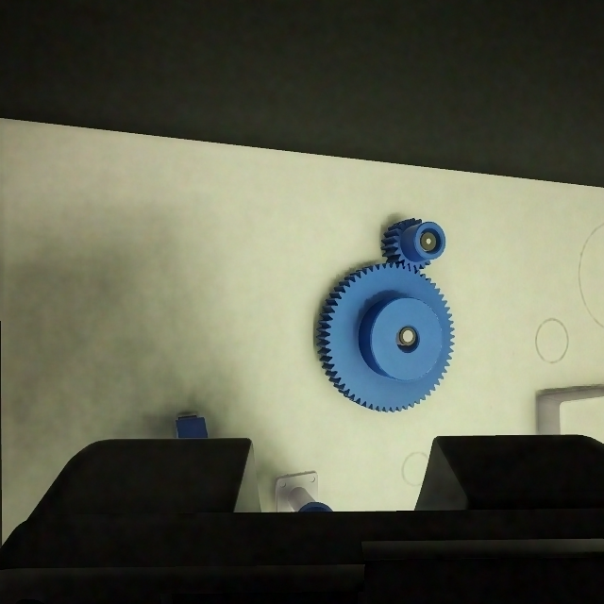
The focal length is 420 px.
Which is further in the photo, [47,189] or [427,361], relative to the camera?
[427,361]

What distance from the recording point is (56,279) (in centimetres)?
14.4

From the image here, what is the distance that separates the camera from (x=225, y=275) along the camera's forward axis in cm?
16.4

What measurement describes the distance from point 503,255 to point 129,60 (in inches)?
7.31

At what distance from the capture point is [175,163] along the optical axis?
0.158 metres

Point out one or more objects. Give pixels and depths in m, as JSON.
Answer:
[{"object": "small blue gear", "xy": [408, 234], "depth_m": 0.174}]

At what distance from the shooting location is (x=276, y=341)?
170mm

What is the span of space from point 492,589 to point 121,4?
0.661ft

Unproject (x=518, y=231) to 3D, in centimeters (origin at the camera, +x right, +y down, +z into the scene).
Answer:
(11.0, -3.6, 21.5)

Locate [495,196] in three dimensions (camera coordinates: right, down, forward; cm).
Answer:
(9.6, -5.2, 21.0)

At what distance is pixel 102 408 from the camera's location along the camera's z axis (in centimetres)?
14.8

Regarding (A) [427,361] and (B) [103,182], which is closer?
(B) [103,182]

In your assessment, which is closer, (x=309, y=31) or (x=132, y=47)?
(x=132, y=47)

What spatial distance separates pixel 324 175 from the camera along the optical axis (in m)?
0.179

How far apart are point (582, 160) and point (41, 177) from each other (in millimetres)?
269

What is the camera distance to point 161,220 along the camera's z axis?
0.512 feet

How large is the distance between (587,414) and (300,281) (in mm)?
160

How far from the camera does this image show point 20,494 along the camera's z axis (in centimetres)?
13.9
